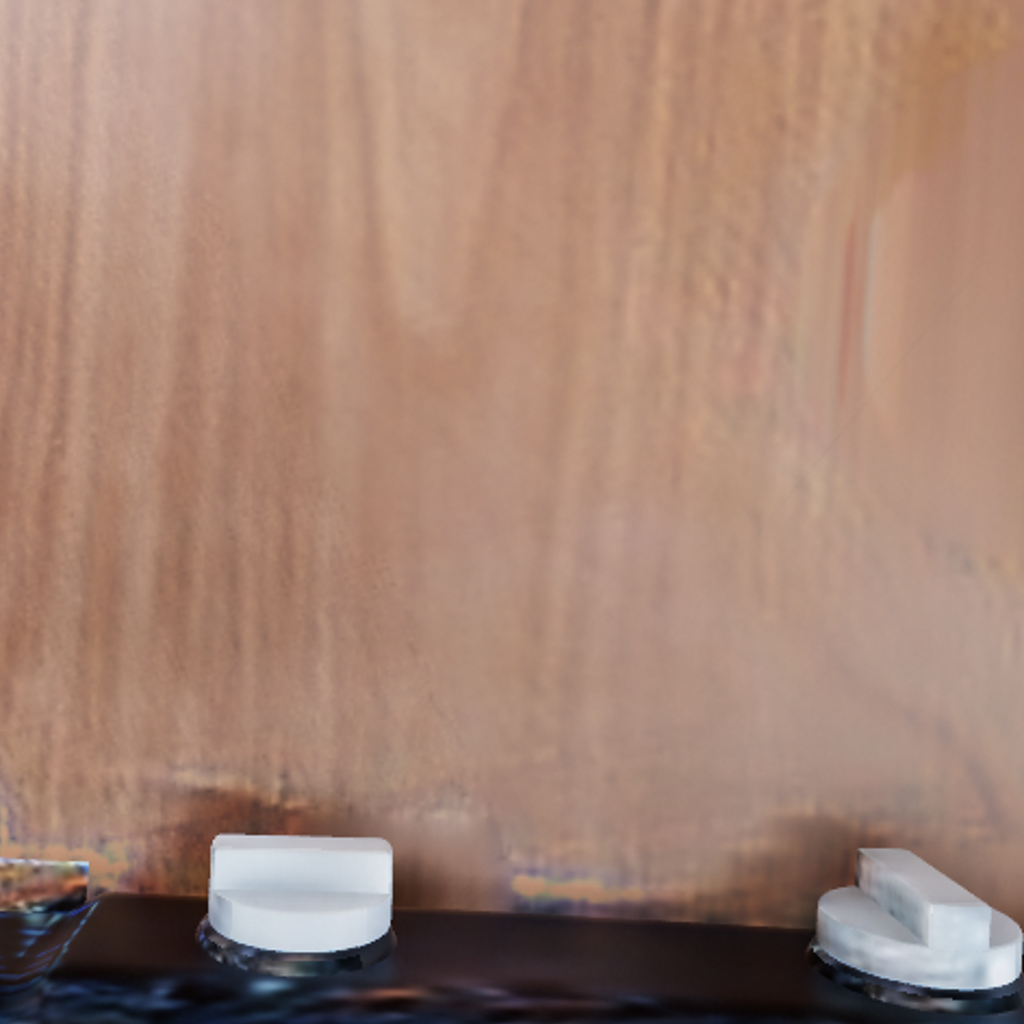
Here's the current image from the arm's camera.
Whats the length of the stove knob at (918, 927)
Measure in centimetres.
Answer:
2.7 centimetres
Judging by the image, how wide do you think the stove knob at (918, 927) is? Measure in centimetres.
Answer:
1.8 centimetres
